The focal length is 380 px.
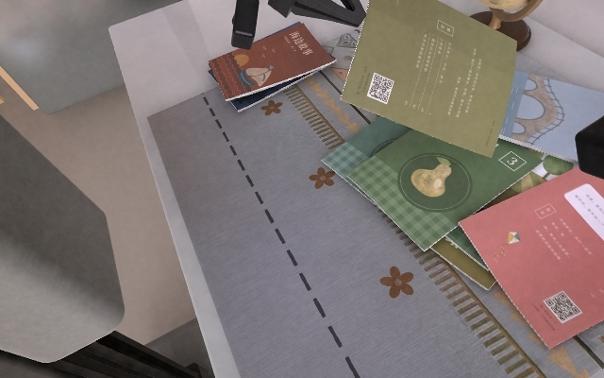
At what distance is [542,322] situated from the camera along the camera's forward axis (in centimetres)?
42.3

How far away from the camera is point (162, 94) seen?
79.9cm

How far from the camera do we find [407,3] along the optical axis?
451mm

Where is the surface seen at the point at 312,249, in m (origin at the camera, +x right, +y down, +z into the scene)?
(0.015, 0.085, 0.527)

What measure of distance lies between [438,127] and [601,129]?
0.32 meters

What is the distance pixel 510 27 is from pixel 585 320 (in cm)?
55.2

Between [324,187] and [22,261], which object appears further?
[324,187]

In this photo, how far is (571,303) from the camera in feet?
1.41

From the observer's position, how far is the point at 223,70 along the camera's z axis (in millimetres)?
783

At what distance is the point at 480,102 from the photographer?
0.48m

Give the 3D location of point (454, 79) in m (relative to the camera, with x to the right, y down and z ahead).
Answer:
(0.190, -0.136, 0.471)

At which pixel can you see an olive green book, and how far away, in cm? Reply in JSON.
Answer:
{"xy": [407, 57], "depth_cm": 44.8}

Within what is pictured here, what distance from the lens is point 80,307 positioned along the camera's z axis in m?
0.33

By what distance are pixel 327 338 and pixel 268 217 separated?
0.644 ft

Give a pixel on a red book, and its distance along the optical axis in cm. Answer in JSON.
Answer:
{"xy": [297, 60], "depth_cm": 76.0}

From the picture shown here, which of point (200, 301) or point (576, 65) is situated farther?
point (576, 65)

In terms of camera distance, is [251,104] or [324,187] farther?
[251,104]

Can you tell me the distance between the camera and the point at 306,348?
0.45 metres

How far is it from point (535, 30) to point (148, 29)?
889 millimetres
